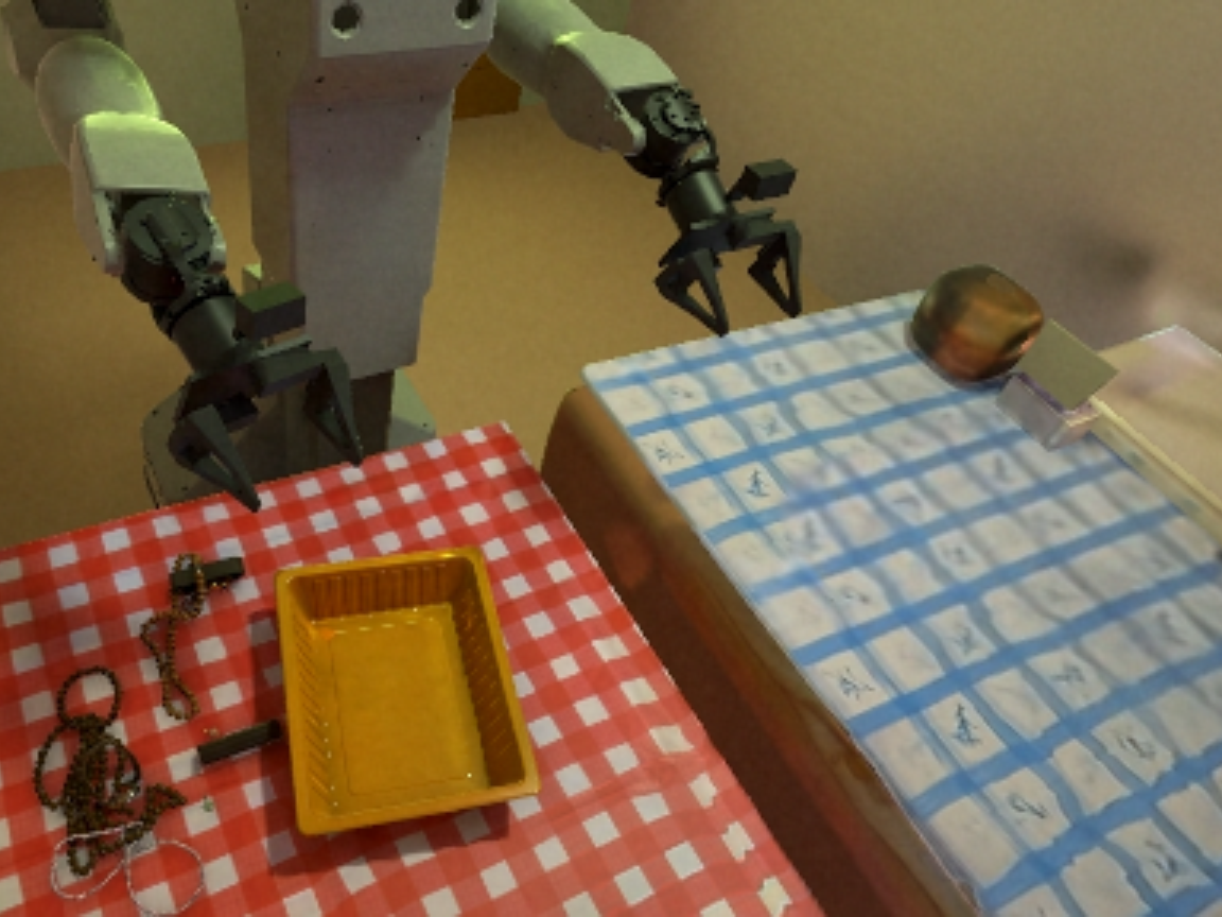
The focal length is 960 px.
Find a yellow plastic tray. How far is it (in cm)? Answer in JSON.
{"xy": [377, 673], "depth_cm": 92.5}
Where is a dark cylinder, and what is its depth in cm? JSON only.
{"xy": [237, 746], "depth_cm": 84.8}
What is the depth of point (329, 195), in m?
1.027
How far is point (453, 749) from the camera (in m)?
0.882
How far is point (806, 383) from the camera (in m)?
1.689
